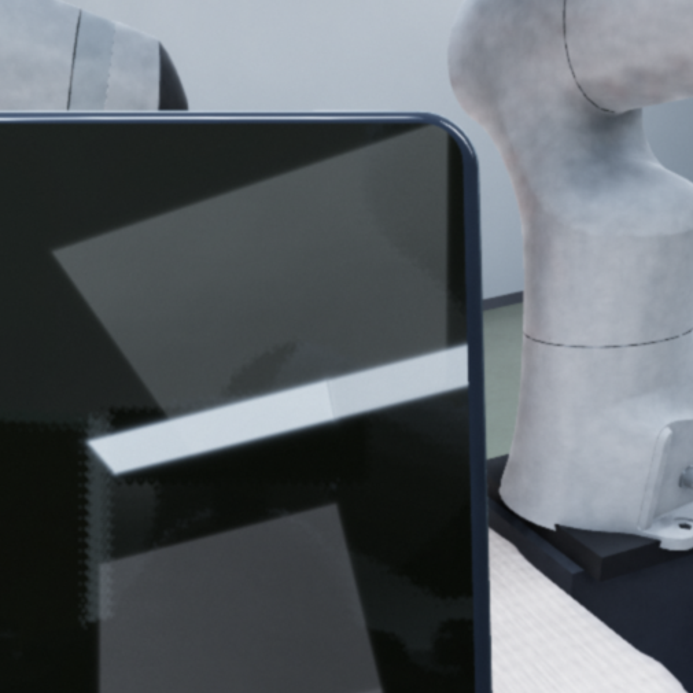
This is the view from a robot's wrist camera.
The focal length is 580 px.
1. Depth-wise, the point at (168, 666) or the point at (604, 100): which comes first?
the point at (168, 666)
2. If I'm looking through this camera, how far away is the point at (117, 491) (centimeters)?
6.0 cm
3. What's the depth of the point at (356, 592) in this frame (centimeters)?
6.1 cm
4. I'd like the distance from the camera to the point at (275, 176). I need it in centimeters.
7.3 cm
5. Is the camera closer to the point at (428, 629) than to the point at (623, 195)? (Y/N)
Y
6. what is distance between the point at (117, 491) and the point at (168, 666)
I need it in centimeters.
2.0 cm
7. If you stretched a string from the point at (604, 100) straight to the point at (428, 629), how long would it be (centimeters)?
41.7 cm
